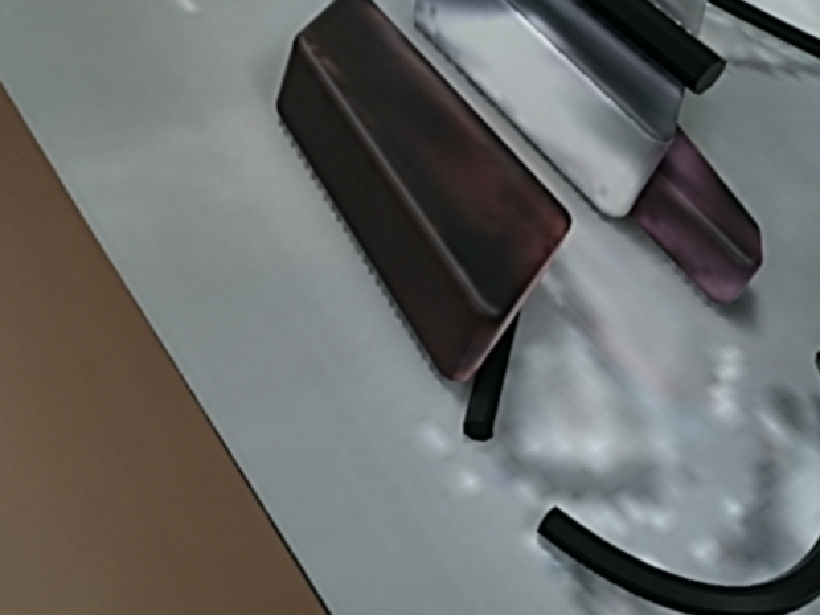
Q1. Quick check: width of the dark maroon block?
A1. Approximately 3.5 cm

